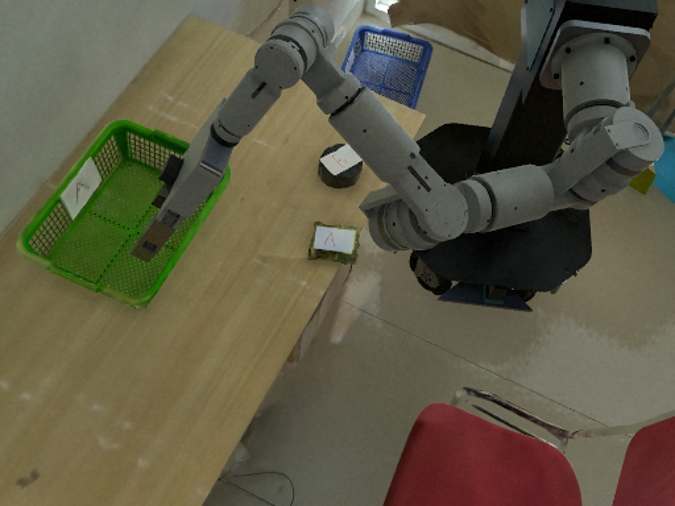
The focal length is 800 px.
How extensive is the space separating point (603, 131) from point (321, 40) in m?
0.481

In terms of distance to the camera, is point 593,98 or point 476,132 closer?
point 593,98

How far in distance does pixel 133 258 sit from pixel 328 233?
0.373m

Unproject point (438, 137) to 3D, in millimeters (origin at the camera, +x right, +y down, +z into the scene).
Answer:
(290, -332, 2302)

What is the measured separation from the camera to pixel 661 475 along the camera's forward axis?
1.376 metres

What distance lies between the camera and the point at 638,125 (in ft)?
4.257

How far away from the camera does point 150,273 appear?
4.919 feet

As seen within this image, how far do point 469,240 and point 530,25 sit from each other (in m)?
0.650

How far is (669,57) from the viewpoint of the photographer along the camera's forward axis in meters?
2.432

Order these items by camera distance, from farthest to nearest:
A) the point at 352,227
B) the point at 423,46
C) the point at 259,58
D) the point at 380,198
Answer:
the point at 423,46
the point at 352,227
the point at 380,198
the point at 259,58

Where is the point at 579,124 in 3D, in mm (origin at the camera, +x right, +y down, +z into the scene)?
(414, -220, 1371)

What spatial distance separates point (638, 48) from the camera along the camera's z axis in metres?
1.438

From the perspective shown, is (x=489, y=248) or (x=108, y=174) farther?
(x=489, y=248)

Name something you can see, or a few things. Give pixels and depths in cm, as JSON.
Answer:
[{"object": "green basket", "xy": [83, 190], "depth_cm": 152.7}, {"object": "green patterned pouch", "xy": [343, 252], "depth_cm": 153.2}, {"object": "blue basket", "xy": [421, 61], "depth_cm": 275.9}]

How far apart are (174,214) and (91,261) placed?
35.4 cm

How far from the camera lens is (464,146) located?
7.521 ft

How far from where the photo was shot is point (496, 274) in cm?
208.9

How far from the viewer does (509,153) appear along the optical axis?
1.906m
